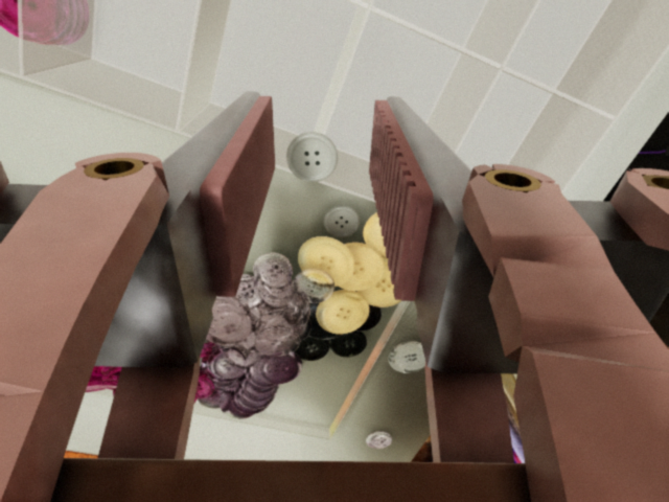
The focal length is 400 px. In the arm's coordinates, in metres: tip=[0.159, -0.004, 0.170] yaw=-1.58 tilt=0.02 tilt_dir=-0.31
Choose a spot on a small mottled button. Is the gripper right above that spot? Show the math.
Small mottled button: at (383, 441)
Going straight down, the gripper lands at: (324, 84)
Gap right in the image ≈ 0.049 m
Gap up in the image ≈ -0.252 m
Image right, in the arm's axes = (cos(yaw), sin(yaw)) = (cos(-1.58), sin(-1.58)) = (-0.009, -1.000)
Image up, in the arm's axes = (-sin(yaw), cos(yaw)) = (1.000, -0.009)
Move = gap right × image right + gap up × image up = 0.049 × (-0.009, -1.000) + (-0.252) × (1.000, -0.009) = (-0.252, -0.047) m
New position = tip + move = (0.159, -0.004) + (-0.252, -0.047) = (-0.093, -0.051) m
Distance to move = √((-0.252)² + (-0.047)²) = 0.256 m
Lined up (within 0.02 m)? 0.256 ≥ 0.02, so no
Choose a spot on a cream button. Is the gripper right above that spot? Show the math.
Cream button: at (310, 252)
Going straight down, the gripper lands at: (324, 84)
Gap right in the image ≈ -0.005 m
Gap up in the image ≈ -0.078 m
Image right, in the arm's axes = (cos(yaw), sin(yaw)) = (cos(-1.58), sin(-1.58)) = (-0.009, -1.000)
Image up, in the arm's axes = (-sin(yaw), cos(yaw)) = (1.000, -0.009)
Move = gap right × image right + gap up × image up = -0.005 × (-0.009, -1.000) + (-0.078) × (1.000, -0.009) = (-0.078, 0.006) m
New position = tip + move = (0.159, -0.004) + (-0.078, 0.006) = (0.081, 0.002) m
Distance to move = √((-0.078)² + 0.006²) = 0.078 m
Lined up (within 0.02 m)? 0.078 ≥ 0.02, so no
